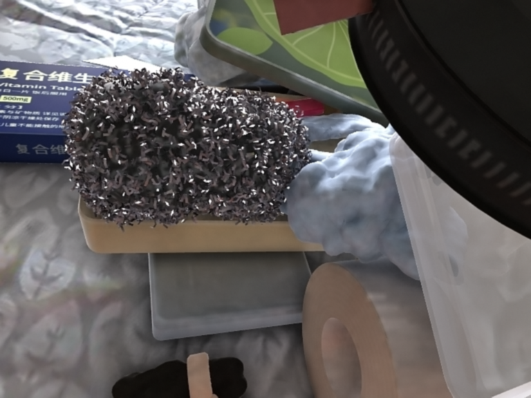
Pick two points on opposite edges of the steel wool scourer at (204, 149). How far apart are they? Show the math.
Actual size ≈ 7.1 cm
Opposite edges: (64, 149), (308, 149)
Apparent size = 308 - 64 = 244 px
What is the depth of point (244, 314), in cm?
14.5
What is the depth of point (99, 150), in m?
0.105
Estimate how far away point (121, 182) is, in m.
0.104
